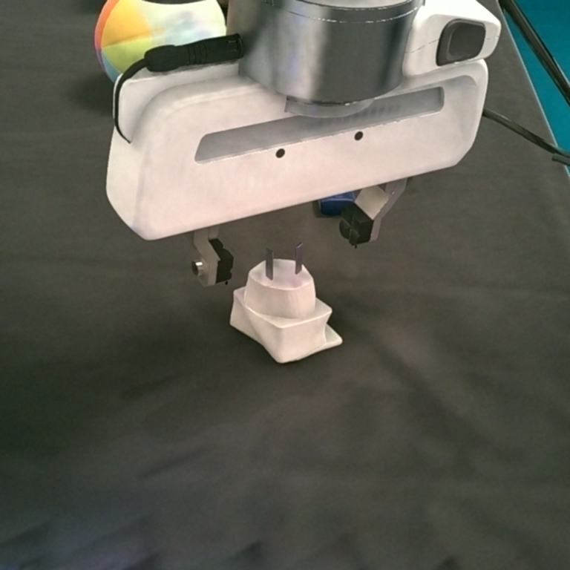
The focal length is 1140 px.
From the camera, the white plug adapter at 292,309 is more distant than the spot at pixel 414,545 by 11.3 cm.
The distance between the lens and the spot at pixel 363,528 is 50.6 cm.
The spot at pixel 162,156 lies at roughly 50.7 cm from the camera.
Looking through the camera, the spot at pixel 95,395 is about 59.0 cm away.
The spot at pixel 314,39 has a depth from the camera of 49.0 cm.
